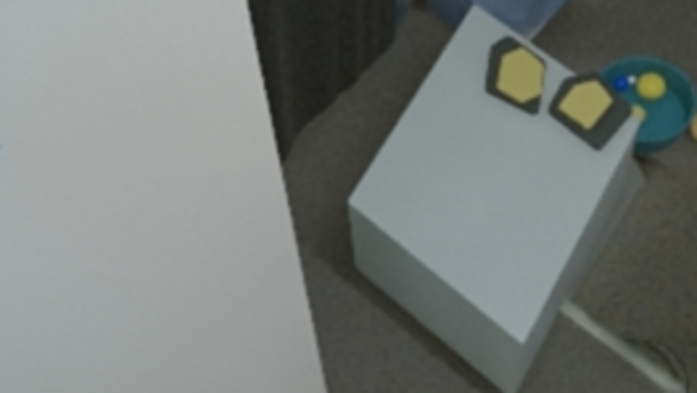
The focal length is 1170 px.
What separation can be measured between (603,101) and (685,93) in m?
0.432

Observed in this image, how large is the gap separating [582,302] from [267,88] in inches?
31.83

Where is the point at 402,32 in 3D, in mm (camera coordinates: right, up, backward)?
(135, 402, -2891)

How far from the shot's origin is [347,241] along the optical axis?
2609 mm

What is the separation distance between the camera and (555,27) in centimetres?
287.3

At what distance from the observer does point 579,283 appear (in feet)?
8.283

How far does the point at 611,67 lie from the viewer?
8.922ft

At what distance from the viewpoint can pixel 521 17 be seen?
262.8cm

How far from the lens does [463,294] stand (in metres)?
2.205

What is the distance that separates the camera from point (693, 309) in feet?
8.131

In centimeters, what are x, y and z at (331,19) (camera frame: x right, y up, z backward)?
(-3.5, 37.6, -251.0)

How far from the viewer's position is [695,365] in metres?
2.416
